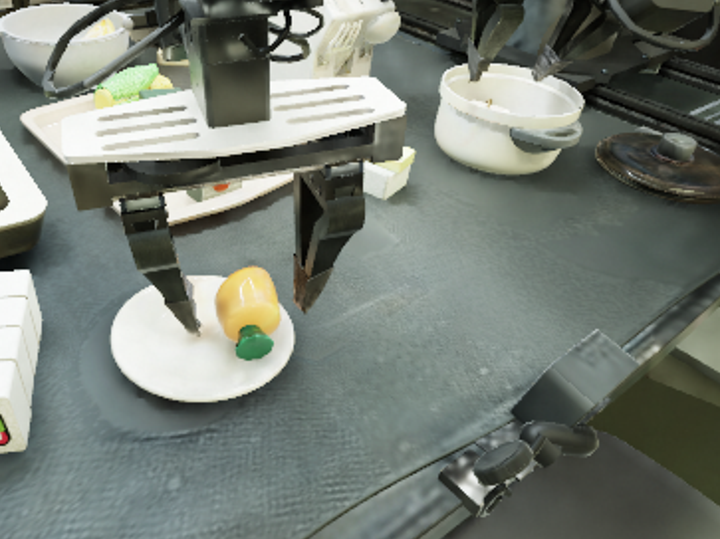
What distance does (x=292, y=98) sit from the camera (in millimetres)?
287

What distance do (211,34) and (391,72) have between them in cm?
51.1

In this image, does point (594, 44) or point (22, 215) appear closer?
point (22, 215)

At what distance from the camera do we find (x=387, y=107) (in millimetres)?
282

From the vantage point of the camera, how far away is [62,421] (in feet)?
0.914

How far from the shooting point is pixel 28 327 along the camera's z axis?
0.944ft

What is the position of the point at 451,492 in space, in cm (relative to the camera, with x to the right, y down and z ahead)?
(4.0, 10.3, 29.0)

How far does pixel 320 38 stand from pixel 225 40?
0.305 metres

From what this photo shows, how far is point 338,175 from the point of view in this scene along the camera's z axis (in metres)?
0.288

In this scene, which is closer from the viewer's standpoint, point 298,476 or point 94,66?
point 298,476

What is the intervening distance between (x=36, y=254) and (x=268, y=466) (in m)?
0.216

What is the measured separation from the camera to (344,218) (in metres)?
0.294

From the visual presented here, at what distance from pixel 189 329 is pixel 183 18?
0.499 ft

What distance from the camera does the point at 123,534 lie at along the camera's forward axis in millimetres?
242

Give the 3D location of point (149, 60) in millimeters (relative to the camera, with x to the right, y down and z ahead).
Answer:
(-234, -233, 662)

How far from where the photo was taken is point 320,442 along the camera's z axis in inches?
11.70
